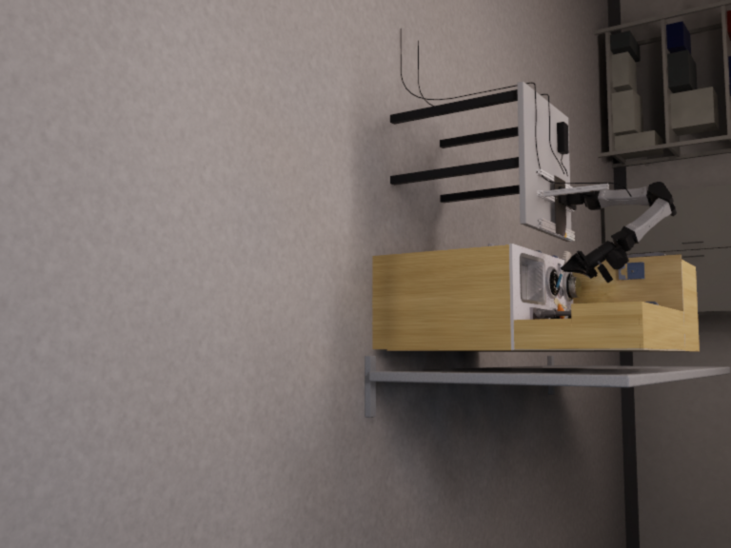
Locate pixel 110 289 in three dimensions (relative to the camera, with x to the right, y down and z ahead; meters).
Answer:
(-0.673, 0.042, 2.008)

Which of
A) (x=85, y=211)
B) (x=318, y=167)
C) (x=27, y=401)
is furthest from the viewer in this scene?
(x=318, y=167)

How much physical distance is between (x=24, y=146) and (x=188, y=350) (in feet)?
2.41

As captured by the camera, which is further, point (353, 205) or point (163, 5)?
point (353, 205)

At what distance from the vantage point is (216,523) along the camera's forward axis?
2.28m

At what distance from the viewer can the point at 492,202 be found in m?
4.16

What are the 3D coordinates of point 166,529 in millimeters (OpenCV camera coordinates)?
(-556, 713, 2118)

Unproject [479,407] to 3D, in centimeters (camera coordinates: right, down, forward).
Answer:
(57.9, 68.1, 386.9)

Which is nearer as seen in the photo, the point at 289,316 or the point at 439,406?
the point at 289,316

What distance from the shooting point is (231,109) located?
244.2cm

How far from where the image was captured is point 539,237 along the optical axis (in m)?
4.74

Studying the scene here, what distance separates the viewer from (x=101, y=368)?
196.9 centimetres

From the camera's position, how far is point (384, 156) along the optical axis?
10.572ft

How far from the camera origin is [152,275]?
2130 mm

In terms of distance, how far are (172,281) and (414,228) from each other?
1.46 m

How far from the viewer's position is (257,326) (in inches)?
97.89

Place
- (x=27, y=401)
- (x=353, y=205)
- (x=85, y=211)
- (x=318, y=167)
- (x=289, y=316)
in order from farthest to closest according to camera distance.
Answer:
1. (x=353, y=205)
2. (x=318, y=167)
3. (x=289, y=316)
4. (x=85, y=211)
5. (x=27, y=401)

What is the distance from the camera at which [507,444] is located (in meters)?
4.15

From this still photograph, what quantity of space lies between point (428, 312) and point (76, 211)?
143.4 centimetres

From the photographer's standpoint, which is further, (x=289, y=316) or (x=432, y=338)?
(x=432, y=338)

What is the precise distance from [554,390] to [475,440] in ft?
3.66

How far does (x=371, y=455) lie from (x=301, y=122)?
1.32 m

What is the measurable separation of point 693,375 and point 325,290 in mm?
1709
